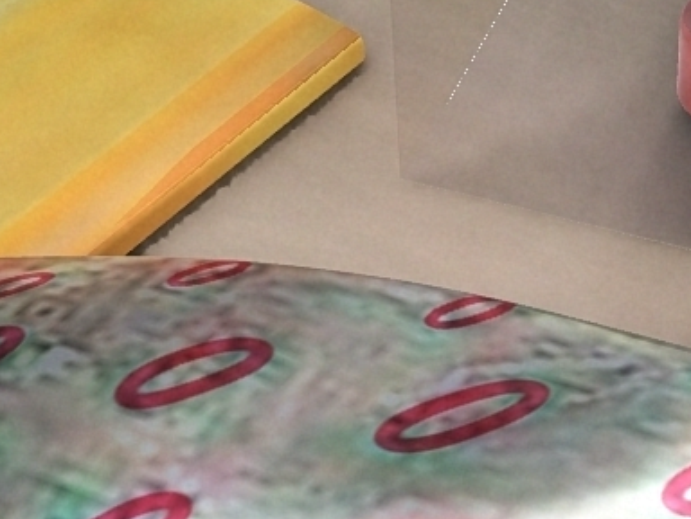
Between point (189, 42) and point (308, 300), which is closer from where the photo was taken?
point (308, 300)

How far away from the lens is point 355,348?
0.530 metres

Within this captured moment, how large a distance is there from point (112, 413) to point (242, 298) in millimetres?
29

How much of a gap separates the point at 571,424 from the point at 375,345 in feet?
0.105

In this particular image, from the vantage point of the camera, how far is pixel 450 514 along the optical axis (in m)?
0.501

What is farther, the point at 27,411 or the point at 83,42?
the point at 83,42

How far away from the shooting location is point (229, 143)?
600mm

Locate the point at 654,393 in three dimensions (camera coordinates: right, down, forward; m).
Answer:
(0.040, 0.017, 0.519)

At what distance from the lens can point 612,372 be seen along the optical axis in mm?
525

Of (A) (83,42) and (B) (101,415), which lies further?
(A) (83,42)

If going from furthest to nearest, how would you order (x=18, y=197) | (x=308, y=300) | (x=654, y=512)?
(x=18, y=197), (x=308, y=300), (x=654, y=512)

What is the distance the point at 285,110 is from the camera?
0.608m

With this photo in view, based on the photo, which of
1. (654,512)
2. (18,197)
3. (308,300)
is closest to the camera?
(654,512)

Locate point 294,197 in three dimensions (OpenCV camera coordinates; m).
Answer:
(-0.008, -0.009, 0.599)

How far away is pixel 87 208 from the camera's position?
590 millimetres

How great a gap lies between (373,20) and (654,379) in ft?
0.402

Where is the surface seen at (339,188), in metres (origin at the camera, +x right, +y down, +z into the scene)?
(-0.001, -0.011, 0.600)

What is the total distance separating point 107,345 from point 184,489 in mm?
30

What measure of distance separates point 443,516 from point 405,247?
9.5 centimetres

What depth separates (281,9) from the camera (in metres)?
0.621

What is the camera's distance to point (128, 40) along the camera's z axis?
0.616m

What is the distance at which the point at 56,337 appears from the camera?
0.535 metres

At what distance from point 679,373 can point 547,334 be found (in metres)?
0.020
